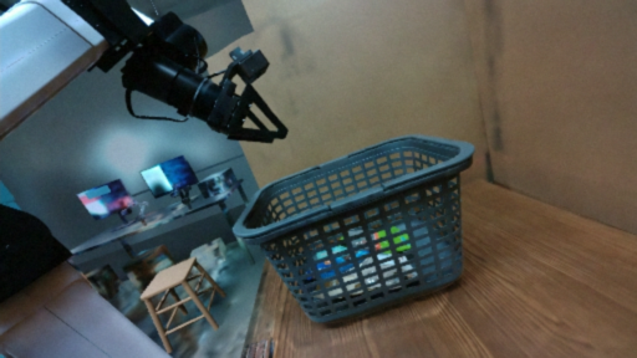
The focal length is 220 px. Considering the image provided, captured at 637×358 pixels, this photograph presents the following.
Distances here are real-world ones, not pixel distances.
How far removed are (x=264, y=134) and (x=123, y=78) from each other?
0.177 metres

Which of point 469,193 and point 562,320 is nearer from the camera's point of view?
point 562,320

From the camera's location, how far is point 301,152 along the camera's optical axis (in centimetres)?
73.0

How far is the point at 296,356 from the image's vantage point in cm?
43.4

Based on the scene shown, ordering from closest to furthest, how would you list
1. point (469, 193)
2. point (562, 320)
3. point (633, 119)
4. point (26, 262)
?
point (26, 262)
point (562, 320)
point (633, 119)
point (469, 193)

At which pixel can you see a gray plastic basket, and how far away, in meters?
[426, 261], 0.503 meters

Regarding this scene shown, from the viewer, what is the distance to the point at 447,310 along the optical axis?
41.6 centimetres

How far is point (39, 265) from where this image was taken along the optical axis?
158mm

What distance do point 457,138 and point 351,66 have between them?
0.410 m

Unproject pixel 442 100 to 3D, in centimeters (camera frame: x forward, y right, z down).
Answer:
(68.9, 38.2, -24.4)

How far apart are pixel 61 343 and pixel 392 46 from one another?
81.2 centimetres

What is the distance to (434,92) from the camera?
683 mm

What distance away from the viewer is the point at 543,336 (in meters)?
0.333

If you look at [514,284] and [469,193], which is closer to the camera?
[514,284]

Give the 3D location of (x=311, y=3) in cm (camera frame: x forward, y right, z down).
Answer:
(61.8, -1.9, -48.8)

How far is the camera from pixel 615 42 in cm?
35.8

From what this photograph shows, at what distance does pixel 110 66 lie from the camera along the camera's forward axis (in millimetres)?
278

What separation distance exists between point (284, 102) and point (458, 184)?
1.718 ft
